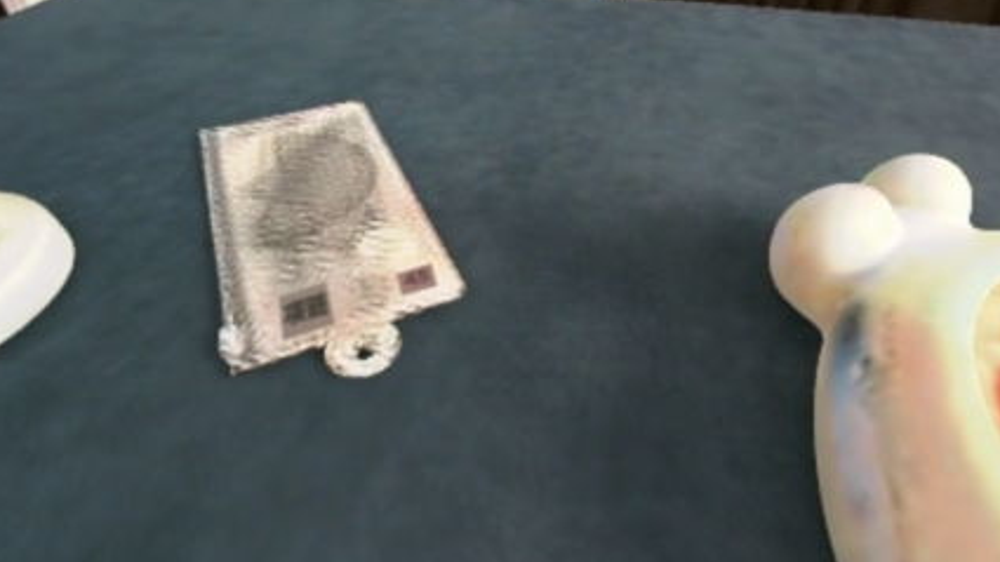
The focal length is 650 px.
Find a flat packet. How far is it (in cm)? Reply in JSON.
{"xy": [276, 224], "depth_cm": 27.7}
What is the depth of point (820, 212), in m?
0.21
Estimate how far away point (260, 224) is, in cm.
27.7
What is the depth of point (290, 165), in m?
0.31
